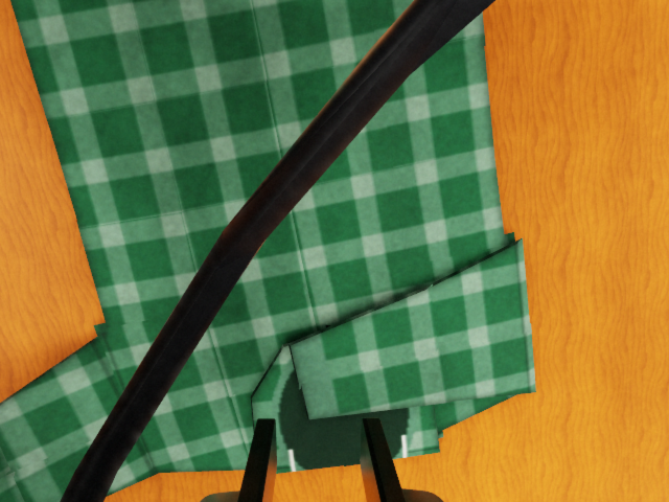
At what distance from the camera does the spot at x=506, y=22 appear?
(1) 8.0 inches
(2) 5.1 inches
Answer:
(1) 8.0 inches
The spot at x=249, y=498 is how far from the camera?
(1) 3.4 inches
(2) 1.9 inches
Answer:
(1) 3.4 inches
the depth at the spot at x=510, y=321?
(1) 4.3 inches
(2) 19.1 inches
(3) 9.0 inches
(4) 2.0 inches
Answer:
(3) 9.0 inches
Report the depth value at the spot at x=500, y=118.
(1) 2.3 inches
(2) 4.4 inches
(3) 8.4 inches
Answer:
(3) 8.4 inches
